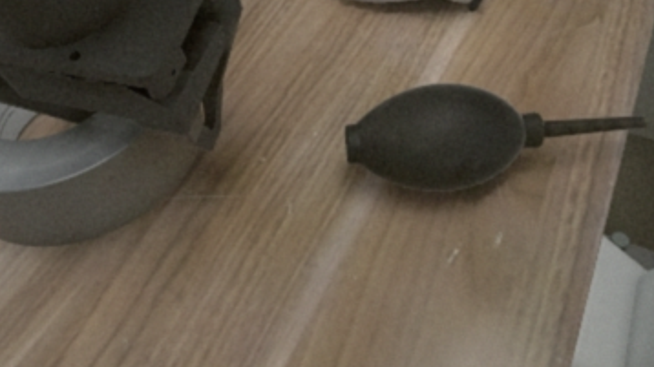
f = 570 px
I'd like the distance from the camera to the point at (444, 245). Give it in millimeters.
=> 281 mm.
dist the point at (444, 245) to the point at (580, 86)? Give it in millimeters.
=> 139 mm.
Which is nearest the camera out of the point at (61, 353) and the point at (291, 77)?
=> The point at (61, 353).
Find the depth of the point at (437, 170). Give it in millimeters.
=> 264 mm.
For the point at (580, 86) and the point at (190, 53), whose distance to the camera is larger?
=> The point at (580, 86).
